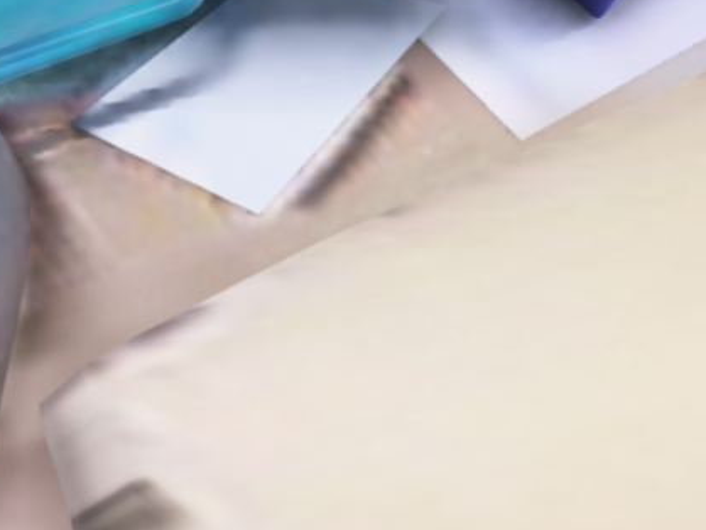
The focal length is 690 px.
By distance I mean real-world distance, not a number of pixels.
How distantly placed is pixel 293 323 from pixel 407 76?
14.7cm

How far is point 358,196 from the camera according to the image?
28.1 cm

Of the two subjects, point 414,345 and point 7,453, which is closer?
point 414,345

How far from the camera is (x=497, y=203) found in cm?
22.1

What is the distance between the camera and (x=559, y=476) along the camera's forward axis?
0.180m

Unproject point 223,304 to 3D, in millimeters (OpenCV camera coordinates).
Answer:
(-38, 12, 200)

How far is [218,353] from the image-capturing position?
192 mm

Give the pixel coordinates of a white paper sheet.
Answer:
(296, 43)

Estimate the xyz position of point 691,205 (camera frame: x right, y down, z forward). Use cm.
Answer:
(10.4, -1.9, 21.7)

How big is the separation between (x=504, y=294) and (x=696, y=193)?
72 millimetres

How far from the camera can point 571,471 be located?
0.181 metres

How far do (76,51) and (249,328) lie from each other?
0.365 ft

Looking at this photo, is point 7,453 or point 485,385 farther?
point 7,453

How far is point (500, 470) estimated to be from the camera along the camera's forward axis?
0.593 ft

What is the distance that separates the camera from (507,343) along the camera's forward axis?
19.5 centimetres

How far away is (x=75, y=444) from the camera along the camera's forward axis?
0.620ft

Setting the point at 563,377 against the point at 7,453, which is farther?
the point at 7,453

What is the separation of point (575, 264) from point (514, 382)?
0.043 m
